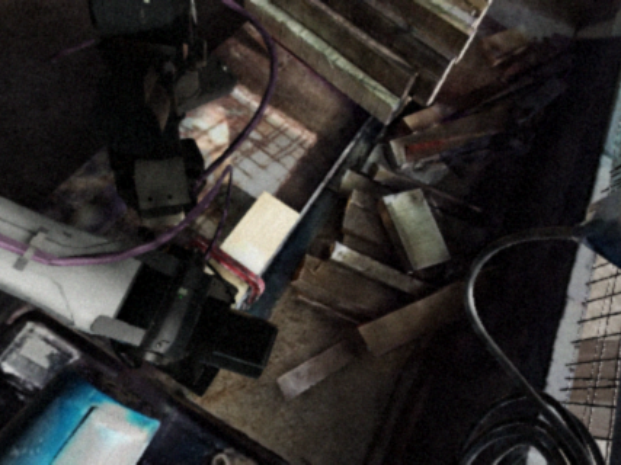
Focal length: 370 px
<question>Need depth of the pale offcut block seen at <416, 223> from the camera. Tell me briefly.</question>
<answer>About 60.4cm.</answer>
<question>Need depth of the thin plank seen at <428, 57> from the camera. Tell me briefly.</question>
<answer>About 61.6cm.</answer>
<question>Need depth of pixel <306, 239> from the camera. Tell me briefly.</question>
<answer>About 63.8cm.</answer>
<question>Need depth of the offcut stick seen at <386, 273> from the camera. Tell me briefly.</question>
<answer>About 57.1cm.</answer>
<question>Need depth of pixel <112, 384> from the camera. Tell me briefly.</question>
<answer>About 35.6cm.</answer>
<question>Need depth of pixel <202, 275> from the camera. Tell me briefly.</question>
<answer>About 28.9cm.</answer>
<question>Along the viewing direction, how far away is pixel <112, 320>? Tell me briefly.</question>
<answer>Estimated at 24.3cm.</answer>
